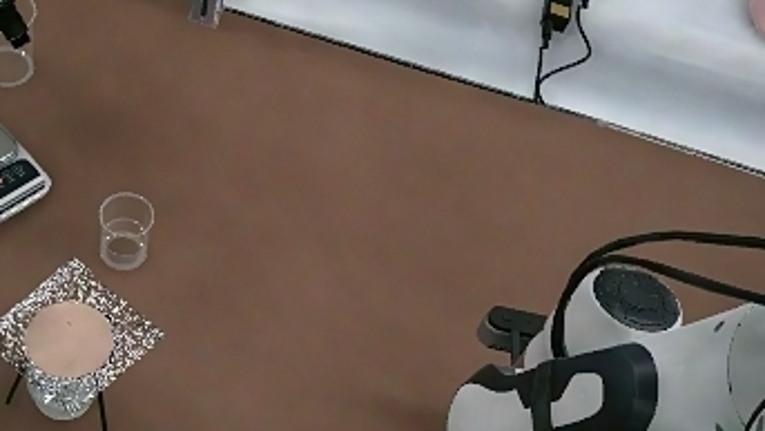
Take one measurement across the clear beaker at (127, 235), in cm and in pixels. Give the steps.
Actual span ≈ 8.6 cm
Opposite edges: (127, 192), (127, 269)
Apparent span = 269 − 192 = 77 px
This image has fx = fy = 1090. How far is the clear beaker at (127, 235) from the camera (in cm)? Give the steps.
Depth = focal length × actual span ÷ apparent span = 1090 × 8.6 ÷ 77 = 121.7 cm
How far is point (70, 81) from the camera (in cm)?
136.2
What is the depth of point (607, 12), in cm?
160.2
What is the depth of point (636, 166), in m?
1.433
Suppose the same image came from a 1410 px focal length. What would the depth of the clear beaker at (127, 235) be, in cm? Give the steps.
Depth = focal length × actual span ÷ apparent span = 1410 × 8.6 ÷ 77 = 157.5 cm
